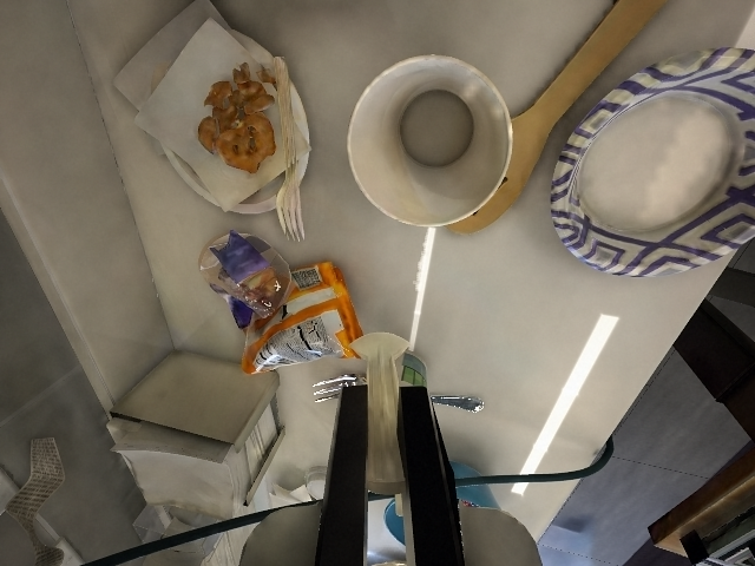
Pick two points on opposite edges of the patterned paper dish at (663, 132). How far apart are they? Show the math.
Actual size ~ 14.9 cm
Edges: (652, 65), (652, 277)
Size in the image = 277 - 65 = 212 px
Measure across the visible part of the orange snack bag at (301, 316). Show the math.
Actual size ~ 10.8 cm
Edges: (253, 323), (353, 309)
Size in the image = sqrt((353 - 253)**2 + (323 - 309)**2) = 101 px
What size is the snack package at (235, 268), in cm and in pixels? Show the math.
Actual size ~ 10.1 cm
Edges: (208, 241), (275, 308)
Size in the image = sqrt((275 - 208)**2 + (308 - 241)**2) = 95 px
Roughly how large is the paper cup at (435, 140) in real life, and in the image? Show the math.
Actual size ~ 9.0 cm
Edges: (346, 140), (513, 140)
Size in the image = 513 - 346 = 167 px
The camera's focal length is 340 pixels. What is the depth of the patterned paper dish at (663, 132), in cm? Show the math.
Depth = focal length * actual size / size in the image = 340 * 14.9 / 212 = 23.9 cm
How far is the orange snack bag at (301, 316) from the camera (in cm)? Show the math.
Depth = focal length * actual size / size in the image = 340 * 10.8 / 101 = 36.4 cm
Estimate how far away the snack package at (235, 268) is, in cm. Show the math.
Depth = focal length * actual size / size in the image = 340 * 10.1 / 95 = 36.1 cm
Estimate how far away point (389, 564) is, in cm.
65.5
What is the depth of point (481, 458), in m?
0.477
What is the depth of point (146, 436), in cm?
39.2
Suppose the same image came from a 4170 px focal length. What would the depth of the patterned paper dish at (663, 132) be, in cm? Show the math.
Depth = focal length * actual size / size in the image = 4170 * 14.9 / 212 = 293.1 cm
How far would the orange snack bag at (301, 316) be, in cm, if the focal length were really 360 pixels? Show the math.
Depth = focal length * actual size / size in the image = 360 * 10.8 / 101 = 38.5 cm
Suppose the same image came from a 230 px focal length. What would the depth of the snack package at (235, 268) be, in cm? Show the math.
Depth = focal length * actual size / size in the image = 230 * 10.1 / 95 = 24.5 cm
